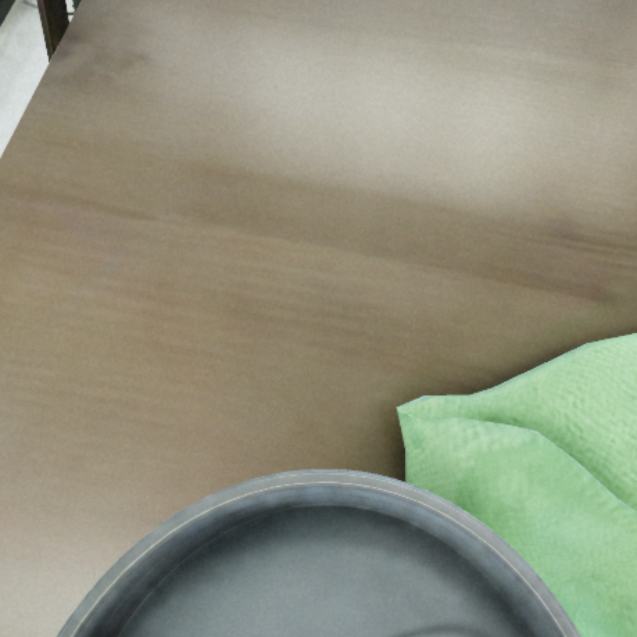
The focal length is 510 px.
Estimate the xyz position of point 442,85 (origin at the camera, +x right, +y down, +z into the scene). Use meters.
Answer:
(0.049, -0.091, 0.198)

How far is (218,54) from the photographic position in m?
0.211

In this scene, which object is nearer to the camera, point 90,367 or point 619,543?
point 619,543

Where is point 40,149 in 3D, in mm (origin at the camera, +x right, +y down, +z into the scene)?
(-101, -63, 202)

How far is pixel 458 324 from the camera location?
166 mm

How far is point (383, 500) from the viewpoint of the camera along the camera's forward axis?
0.066 metres

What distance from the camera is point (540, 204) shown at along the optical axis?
0.178 metres

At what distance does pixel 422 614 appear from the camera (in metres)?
0.064

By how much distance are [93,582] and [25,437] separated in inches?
1.91

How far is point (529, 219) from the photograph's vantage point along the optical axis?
0.176 m

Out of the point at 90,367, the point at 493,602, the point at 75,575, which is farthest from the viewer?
the point at 90,367

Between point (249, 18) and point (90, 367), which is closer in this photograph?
point (90, 367)

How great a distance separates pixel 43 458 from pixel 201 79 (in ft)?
0.484

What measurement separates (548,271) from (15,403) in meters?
0.178

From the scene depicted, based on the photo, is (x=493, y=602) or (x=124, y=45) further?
(x=124, y=45)

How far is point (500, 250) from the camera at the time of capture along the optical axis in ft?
0.569

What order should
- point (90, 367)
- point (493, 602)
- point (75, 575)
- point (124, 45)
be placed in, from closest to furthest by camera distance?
1. point (493, 602)
2. point (75, 575)
3. point (90, 367)
4. point (124, 45)

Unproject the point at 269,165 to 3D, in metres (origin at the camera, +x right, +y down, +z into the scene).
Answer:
(-0.017, -0.056, 0.192)

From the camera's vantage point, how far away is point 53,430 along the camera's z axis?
0.167 meters

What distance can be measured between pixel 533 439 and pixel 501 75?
14.6cm

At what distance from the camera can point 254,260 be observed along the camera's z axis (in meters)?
0.180

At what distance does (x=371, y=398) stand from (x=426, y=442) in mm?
29

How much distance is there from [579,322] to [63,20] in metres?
0.233
